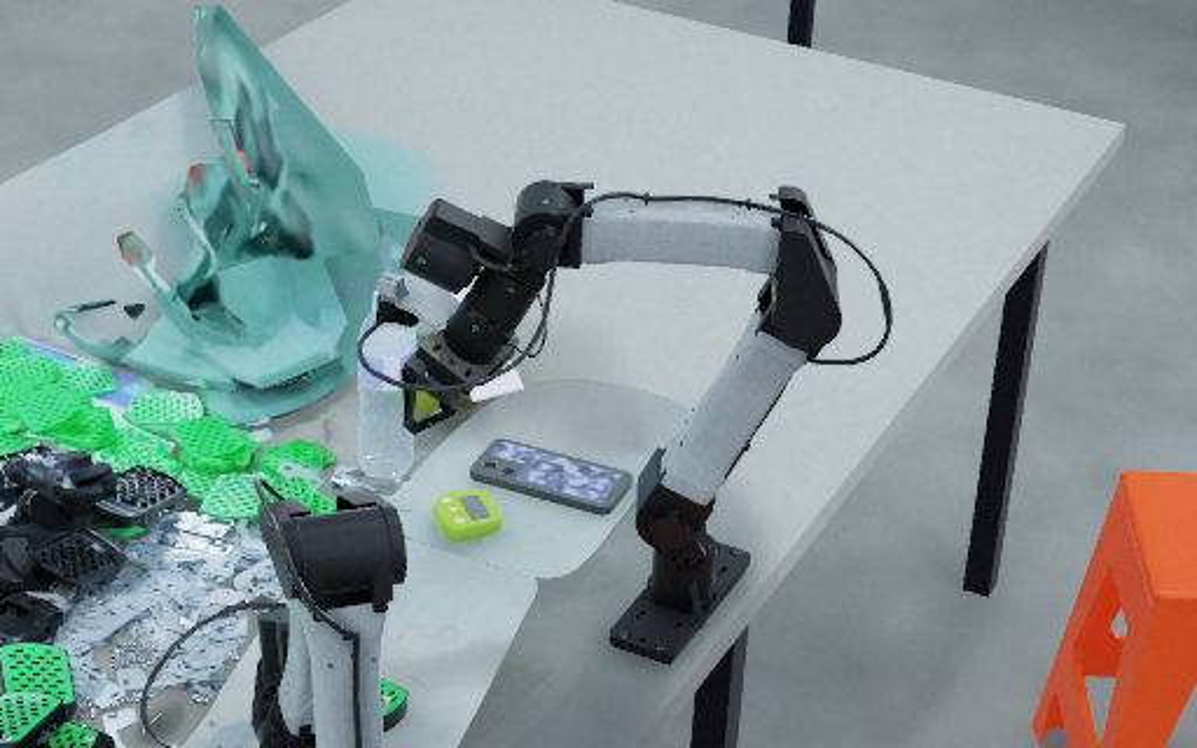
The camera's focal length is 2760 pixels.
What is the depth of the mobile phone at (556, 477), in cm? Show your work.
Actual size ≈ 16.5 cm
Edges: (479, 457), (624, 496)
Apparent size = √((624 - 479)² + (496 - 457)²) = 150 px
Depth = focal length × actual size / apparent size = 2760 × 16.5 / 150 = 303.6 cm
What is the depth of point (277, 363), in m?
3.054
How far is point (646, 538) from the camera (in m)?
2.662
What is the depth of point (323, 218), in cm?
323.2
